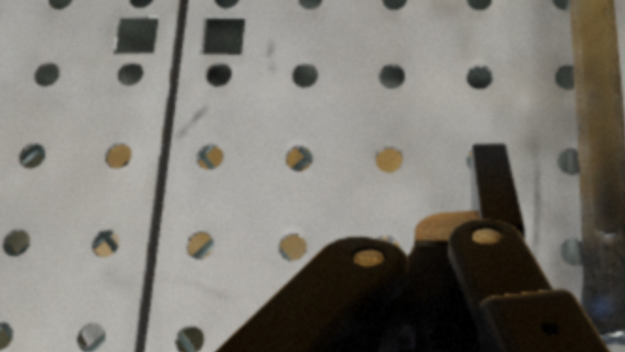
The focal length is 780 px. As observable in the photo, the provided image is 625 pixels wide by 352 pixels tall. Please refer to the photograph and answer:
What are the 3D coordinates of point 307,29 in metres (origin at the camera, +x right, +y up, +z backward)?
(-0.001, 0.043, -0.232)

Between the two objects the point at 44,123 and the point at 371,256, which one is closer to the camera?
the point at 371,256

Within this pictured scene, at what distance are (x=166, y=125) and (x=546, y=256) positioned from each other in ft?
0.371

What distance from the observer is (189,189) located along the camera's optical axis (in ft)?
0.730

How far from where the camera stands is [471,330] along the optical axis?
0.123 m

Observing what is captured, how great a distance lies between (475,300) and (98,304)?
5.41 inches

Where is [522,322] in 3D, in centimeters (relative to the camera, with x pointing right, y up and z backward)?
(2.5, -1.8, -9.2)

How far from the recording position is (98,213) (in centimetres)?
22.5

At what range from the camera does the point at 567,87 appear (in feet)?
1.031

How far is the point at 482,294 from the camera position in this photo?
0.105 meters

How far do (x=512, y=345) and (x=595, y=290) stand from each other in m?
0.078

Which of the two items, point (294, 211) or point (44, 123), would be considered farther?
point (44, 123)

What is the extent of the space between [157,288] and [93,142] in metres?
0.048

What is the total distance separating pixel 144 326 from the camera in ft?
0.699

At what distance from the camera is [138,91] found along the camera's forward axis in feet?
0.767

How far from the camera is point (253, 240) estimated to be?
21.5cm
